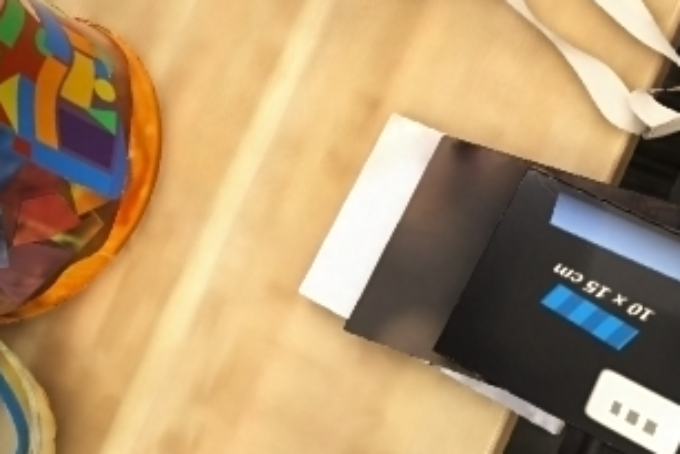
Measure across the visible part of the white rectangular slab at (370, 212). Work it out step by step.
True span: about 15.0 cm
Edge pixels: (323, 305), (418, 122)
Span in pixels = sqrt((418 - 323)^2 + (305 - 122)^2) = 206 px
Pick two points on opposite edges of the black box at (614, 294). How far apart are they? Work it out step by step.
True span: about 13.3 cm
Edge pixels: (551, 416), (654, 221)
Span in pixels = sqrt((654 - 551)^2 + (416 - 221)^2) = 221 px
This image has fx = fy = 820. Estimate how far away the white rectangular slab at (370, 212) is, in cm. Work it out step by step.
Depth = focal length * true span / span in pixels = 820 * 15.0 / 206 = 59.7 cm
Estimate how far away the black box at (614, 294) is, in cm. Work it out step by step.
Depth = focal length * true span / span in pixels = 820 * 13.3 / 221 = 49.3 cm
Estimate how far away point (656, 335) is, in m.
0.488
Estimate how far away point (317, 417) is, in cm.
60.5
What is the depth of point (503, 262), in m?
0.522
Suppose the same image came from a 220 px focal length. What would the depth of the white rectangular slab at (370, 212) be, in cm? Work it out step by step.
Depth = focal length * true span / span in pixels = 220 * 15.0 / 206 = 16.0 cm
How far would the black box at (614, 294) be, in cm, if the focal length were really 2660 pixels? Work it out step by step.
Depth = focal length * true span / span in pixels = 2660 * 13.3 / 221 = 160.1 cm
